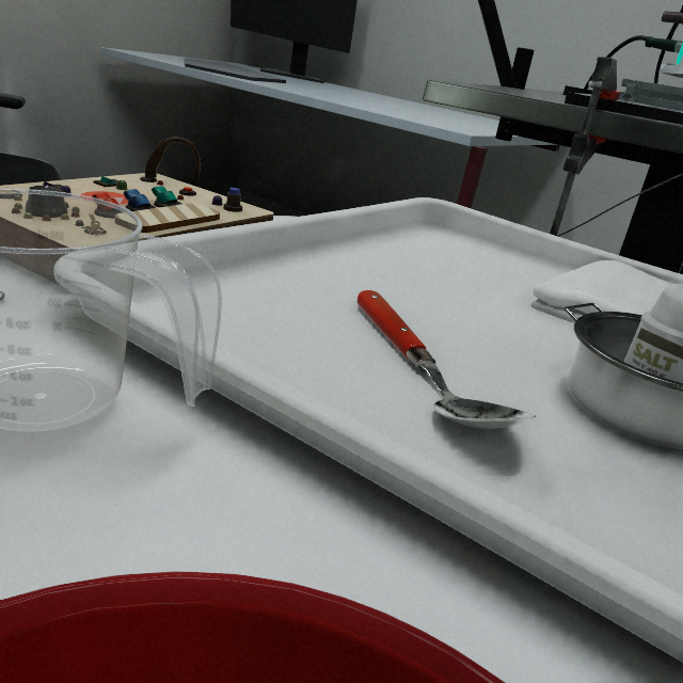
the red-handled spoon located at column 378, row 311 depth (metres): 0.421
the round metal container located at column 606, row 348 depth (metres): 0.404
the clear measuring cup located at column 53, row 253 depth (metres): 0.231
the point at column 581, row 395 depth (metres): 0.358
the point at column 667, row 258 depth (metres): 0.882
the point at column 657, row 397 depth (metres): 0.325
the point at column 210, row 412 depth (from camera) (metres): 0.311
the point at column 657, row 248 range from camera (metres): 0.884
